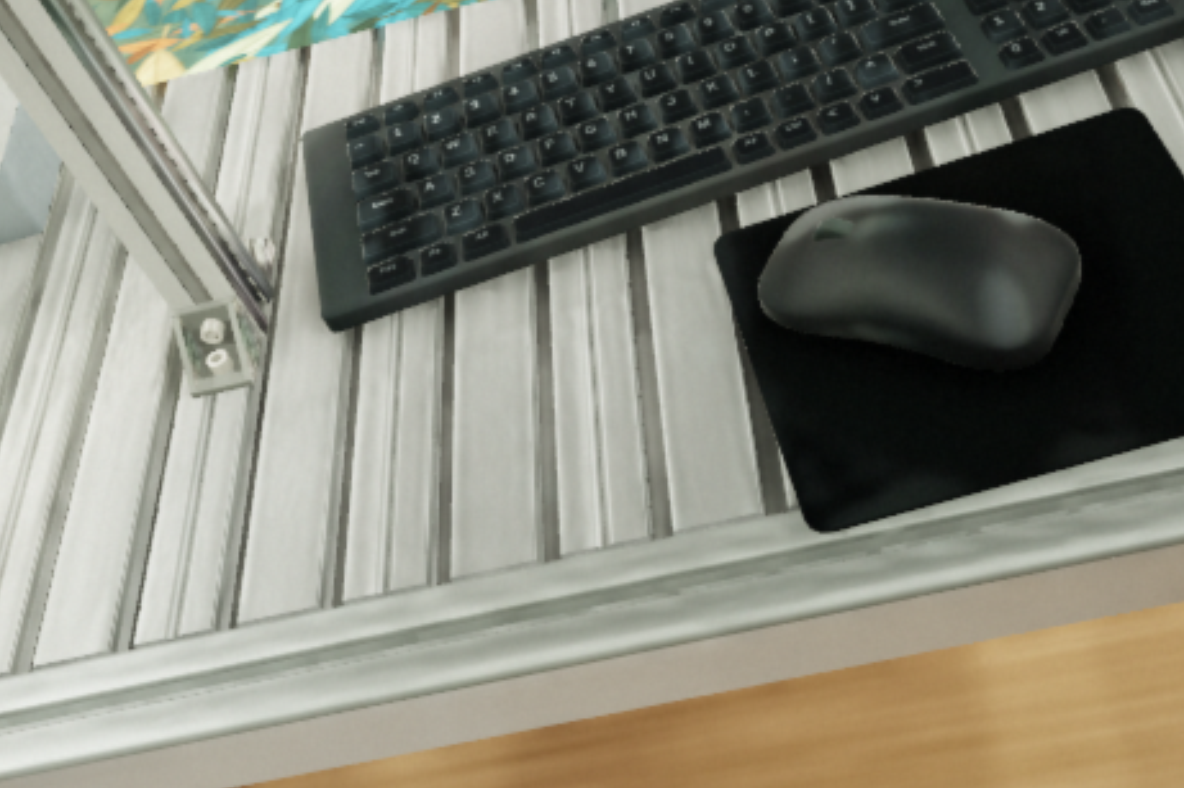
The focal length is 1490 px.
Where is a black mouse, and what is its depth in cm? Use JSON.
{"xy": [977, 270], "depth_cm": 50.1}
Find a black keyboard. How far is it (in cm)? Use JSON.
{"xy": [692, 142], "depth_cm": 61.5}
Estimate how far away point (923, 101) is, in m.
0.597
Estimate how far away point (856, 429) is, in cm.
51.2
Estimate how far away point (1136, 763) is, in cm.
116.8
